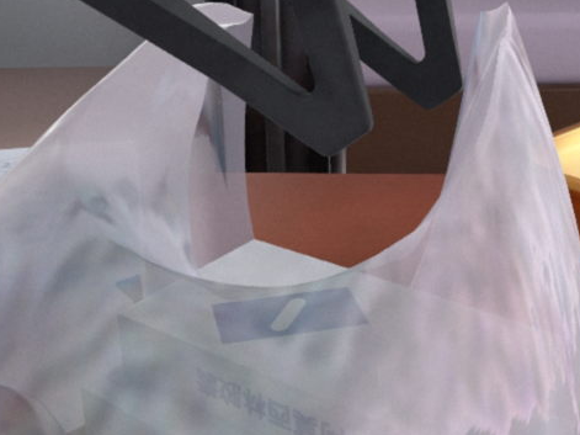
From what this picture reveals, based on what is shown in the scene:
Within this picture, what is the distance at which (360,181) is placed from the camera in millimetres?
475

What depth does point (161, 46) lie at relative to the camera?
221 mm

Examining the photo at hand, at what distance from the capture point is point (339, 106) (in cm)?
21.5

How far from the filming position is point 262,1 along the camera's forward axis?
67.1cm

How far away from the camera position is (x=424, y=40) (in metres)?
0.288

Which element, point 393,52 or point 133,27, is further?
point 393,52

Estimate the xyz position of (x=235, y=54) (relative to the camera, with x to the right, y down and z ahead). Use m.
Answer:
(-0.013, -0.038, 0.218)

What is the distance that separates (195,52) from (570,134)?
215 mm

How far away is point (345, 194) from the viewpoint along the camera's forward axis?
460 millimetres

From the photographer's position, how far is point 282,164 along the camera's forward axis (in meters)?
0.722

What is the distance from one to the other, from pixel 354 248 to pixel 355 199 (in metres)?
0.056

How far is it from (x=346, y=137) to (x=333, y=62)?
1.8 cm

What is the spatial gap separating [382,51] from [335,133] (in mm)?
87

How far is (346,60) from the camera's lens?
0.690ft

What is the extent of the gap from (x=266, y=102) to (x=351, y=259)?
0.181 m

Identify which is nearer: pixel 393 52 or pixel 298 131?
pixel 298 131

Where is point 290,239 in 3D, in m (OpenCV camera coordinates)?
(0.000, 0.010, 0.413)

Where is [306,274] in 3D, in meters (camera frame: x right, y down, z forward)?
(0.005, 0.017, 0.279)

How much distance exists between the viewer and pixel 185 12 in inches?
8.71

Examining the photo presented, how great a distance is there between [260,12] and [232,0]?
2.6 centimetres
